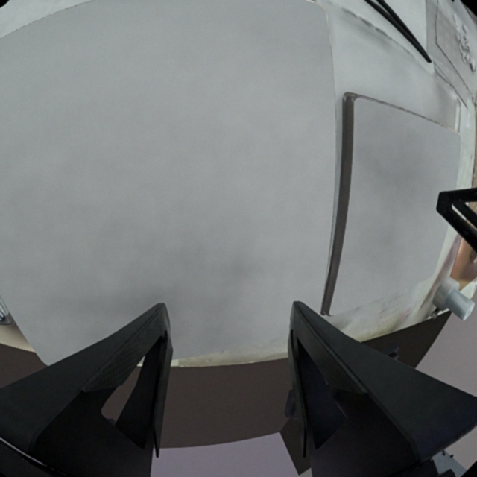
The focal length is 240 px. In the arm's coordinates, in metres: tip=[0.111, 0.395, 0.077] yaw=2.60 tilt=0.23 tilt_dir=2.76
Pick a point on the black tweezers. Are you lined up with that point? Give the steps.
Black tweezers: at (399, 23)
Going straight down, the gripper lands at: (214, 278)
Gap right in the picture ≈ 0.197 m
Gap up in the picture ≈ 0.217 m
Picture right, in the arm's axes = (cos(yaw), sin(yaw)) = (cos(2.60), sin(2.60)) = (-0.857, 0.516)
Picture up, in the arm's axes = (-sin(yaw), cos(yaw)) = (-0.516, -0.857)
Move = gap right × picture right + gap up × picture up = 0.197 × (-0.857, 0.516) + 0.217 × (-0.516, -0.857) = (-0.281, -0.084) m
New position = tip + move = (0.111, 0.395) + (-0.281, -0.084) = (-0.170, 0.311) m
Length of the move = √((-0.281)² + (-0.084)²) = 0.293 m
Lined up (within 0.02 m)? 0.293 ≥ 0.02, so no
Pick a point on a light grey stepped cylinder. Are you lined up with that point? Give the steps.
Light grey stepped cylinder: at (444, 299)
Going straight down, the gripper lands at: (214, 278)
Gap right in the picture ≈ 0.394 m
Gap up in the picture ≈ -0.150 m
Picture right, in the arm's axes = (cos(yaw), sin(yaw)) = (cos(2.60), sin(2.60)) = (-0.857, 0.516)
Picture up, in the arm's axes = (-sin(yaw), cos(yaw)) = (-0.516, -0.857)
Move = gap right × picture right + gap up × picture up = 0.394 × (-0.857, 0.516) + (-0.150) × (-0.516, -0.857) = (-0.260, 0.332) m
New position = tip + move = (0.111, 0.395) + (-0.260, 0.332) = (-0.149, 0.727) m
Length of the move = √((-0.260)² + 0.332²) = 0.422 m
Lined up (within 0.02 m)? 0.422 ≥ 0.02, so no
